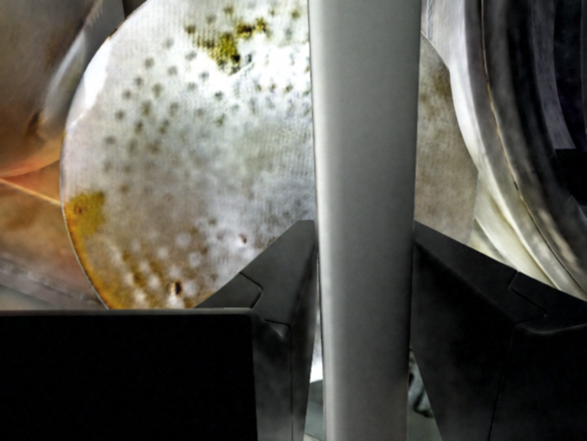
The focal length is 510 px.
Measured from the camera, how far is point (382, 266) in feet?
0.295

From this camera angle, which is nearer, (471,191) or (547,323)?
(547,323)

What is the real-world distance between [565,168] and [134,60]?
24.2 cm

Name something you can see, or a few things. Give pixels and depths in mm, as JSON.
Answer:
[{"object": "steel ladle", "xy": [352, 298], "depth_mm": 91}]

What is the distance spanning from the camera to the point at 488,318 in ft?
0.218

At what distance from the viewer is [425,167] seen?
0.308 metres

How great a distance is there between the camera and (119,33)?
0.283 m

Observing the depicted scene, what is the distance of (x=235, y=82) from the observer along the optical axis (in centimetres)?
32.4

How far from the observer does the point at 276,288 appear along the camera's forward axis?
7.2 centimetres

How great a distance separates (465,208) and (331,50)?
0.735 ft

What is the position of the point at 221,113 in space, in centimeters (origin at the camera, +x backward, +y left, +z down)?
(-33.1, 4.7, -7.0)

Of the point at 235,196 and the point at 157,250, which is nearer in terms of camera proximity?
the point at 157,250

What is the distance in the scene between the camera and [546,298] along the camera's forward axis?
0.222ft

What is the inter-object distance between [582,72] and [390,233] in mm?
123

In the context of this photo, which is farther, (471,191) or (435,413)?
(471,191)

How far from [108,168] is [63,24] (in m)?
0.087

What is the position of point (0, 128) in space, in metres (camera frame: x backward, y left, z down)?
(-0.243, 0.141, -0.044)

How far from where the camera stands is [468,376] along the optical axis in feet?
0.242
